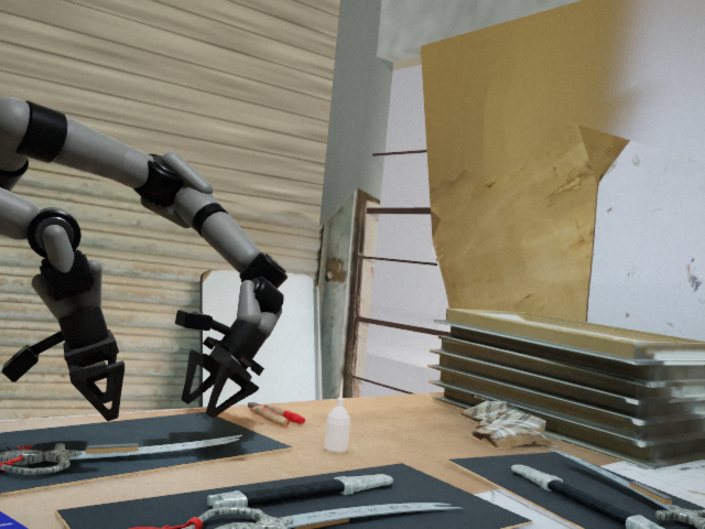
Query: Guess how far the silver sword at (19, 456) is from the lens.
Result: 0.93 m.
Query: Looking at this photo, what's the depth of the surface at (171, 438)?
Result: 1.13 m.
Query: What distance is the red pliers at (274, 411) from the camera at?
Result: 1.36 m.
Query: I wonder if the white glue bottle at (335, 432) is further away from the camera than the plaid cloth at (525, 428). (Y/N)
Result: N.
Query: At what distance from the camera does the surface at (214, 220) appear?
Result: 1.23 m.
